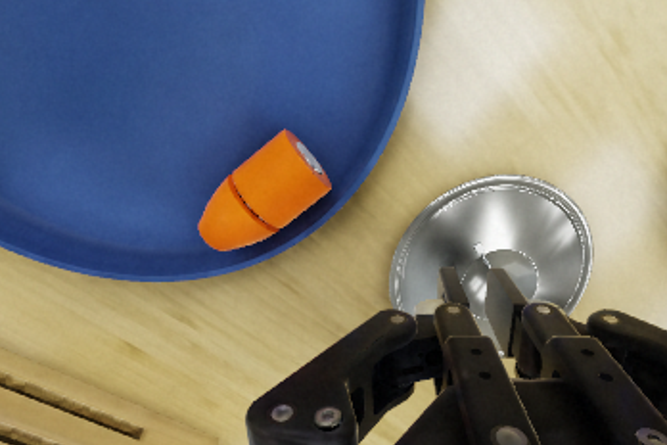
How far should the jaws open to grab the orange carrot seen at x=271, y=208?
It measures about 3.1 cm.
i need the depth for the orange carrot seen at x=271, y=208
It's 16.6 cm away.
